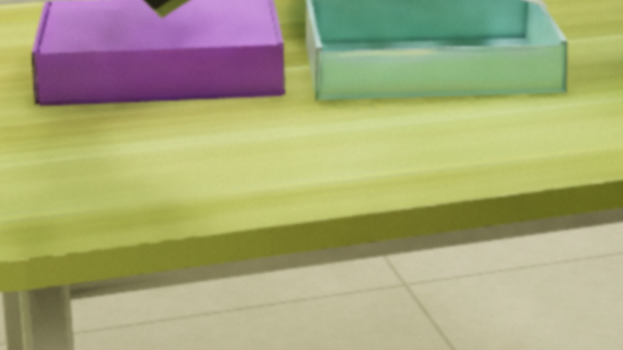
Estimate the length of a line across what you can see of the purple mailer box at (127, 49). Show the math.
Actual size ≈ 22.2 cm
Opposite edges: (32, 53), (283, 44)
Size in pixels = √((283 − 32)² + (53 − 44)²) = 251 px
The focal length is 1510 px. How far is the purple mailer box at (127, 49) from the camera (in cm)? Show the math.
Depth = focal length × actual size ÷ size in pixels = 1510 × 22.2 ÷ 251 = 133.6 cm
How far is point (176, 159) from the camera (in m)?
1.23
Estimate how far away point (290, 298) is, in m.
2.54
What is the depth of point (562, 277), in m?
2.59
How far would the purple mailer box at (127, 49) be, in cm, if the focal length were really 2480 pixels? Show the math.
Depth = focal length × actual size ÷ size in pixels = 2480 × 22.2 ÷ 251 = 219.3 cm
